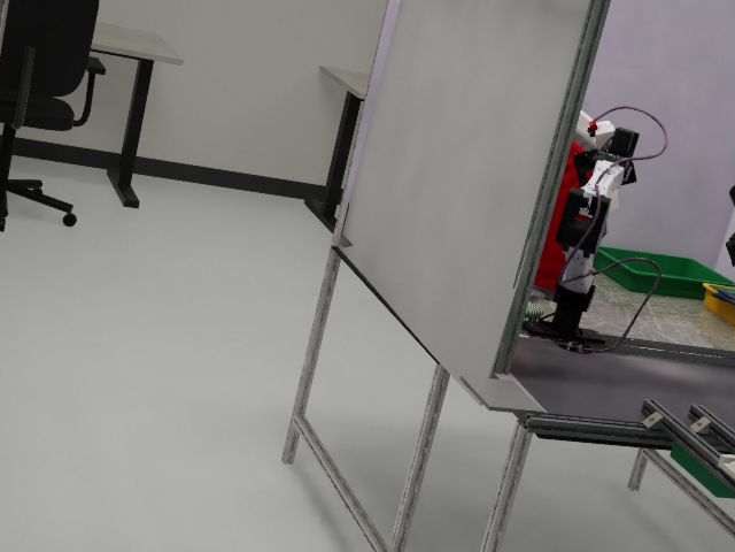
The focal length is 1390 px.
Looking through the camera, the spot at column 445, row 211 is about 3.23 m away.
The depth at the spot at column 479, row 307 is 2.98 m.
From the lens, the spot at column 323, row 292 is about 3.95 m away.
The straight-line distance between the spot at column 619, row 35 and the spot at column 431, row 138 is 0.85 m.
Out of the spot at column 619, row 35 and the spot at column 431, row 138, the one further from the camera is the spot at column 619, row 35.
The spot at column 471, row 109 appears at a camera distance of 3.19 m.
